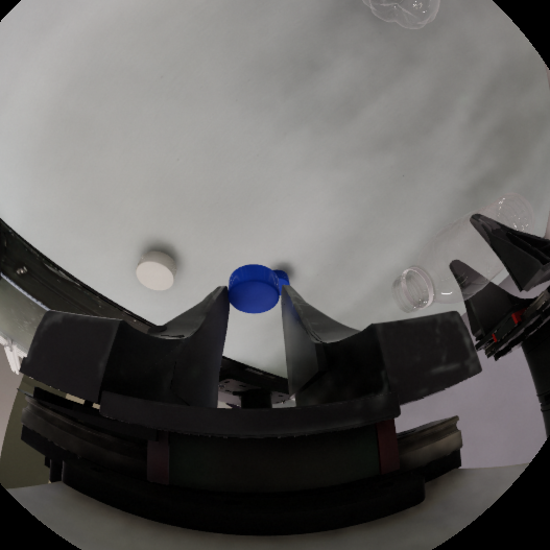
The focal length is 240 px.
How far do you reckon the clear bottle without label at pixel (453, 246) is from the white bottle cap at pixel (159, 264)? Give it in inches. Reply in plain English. The distance separating the clear bottle without label at pixel (453, 246) and the white bottle cap at pixel (159, 264) is roughly 9.8 inches.
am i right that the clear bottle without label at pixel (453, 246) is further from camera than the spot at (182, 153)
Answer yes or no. No
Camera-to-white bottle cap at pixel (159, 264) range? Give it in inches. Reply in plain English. The scene depth at the white bottle cap at pixel (159, 264) is 8.3 inches.
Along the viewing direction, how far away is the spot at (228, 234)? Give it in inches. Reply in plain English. The spot at (228, 234) appears at a camera distance of 8.5 inches.
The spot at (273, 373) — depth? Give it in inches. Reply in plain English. In this image, the depth of the spot at (273, 373) is roughly 17.4 inches.
